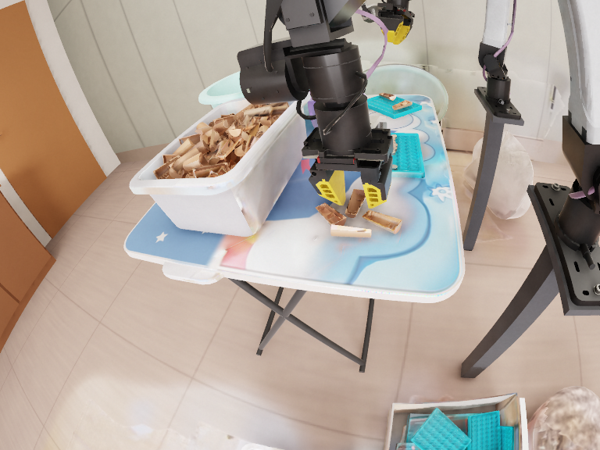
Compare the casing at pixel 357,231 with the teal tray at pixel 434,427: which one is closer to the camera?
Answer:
The casing
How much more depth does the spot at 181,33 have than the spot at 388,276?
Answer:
100.0 cm
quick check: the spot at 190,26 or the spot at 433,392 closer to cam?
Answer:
The spot at 433,392
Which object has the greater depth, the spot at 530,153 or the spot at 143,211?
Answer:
The spot at 143,211
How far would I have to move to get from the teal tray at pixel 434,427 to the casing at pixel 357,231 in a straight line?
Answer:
50.6 cm
